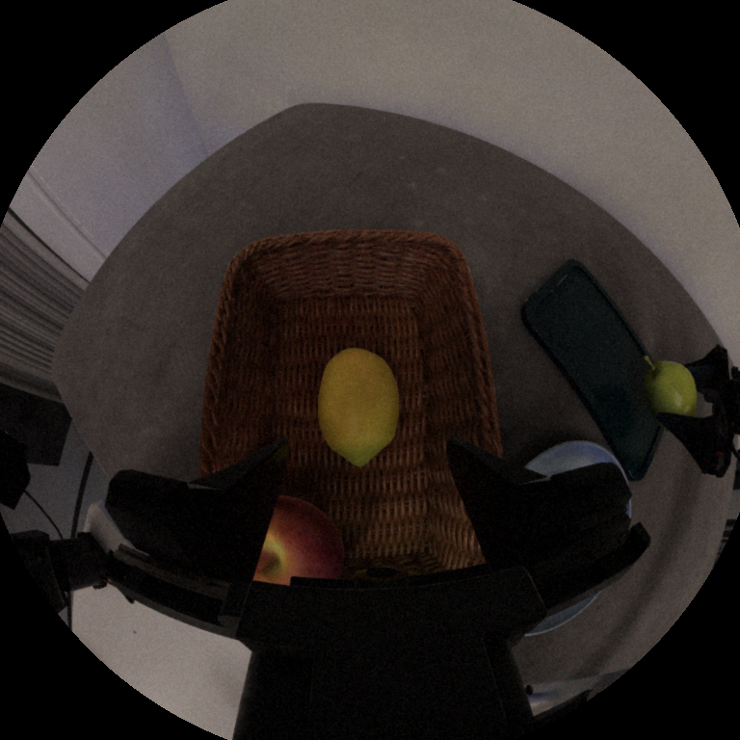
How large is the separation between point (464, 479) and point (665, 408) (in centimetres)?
26.3

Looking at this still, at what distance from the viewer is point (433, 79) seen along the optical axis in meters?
0.29

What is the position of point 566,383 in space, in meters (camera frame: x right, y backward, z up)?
(0.203, -0.232, -0.014)

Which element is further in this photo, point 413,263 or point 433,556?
point 413,263

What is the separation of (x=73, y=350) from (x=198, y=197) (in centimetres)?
31.4

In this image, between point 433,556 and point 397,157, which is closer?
point 433,556

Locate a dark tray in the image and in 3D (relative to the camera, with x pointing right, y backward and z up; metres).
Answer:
(584, 322), at (0.251, -0.248, 0.056)

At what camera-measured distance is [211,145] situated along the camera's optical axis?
664 mm

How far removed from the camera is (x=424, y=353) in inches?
9.18

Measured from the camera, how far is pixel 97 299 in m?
0.26

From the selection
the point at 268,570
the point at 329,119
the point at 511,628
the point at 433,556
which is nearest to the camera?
the point at 511,628

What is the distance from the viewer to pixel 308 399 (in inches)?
8.26

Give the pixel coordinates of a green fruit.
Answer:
(674, 385)

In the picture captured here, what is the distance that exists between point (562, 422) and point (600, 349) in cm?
11.1

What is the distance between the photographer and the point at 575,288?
261 millimetres

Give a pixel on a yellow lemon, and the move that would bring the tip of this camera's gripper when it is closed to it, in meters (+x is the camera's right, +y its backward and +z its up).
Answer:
[345, 419], offset (-0.015, -0.023, 0.011)

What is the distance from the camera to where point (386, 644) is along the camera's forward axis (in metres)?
0.02

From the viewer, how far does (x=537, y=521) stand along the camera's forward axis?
6.1 cm

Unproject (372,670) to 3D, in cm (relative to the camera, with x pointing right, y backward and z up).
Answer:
(0.0, -2.0, -3.9)

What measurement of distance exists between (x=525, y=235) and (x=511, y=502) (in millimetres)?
346
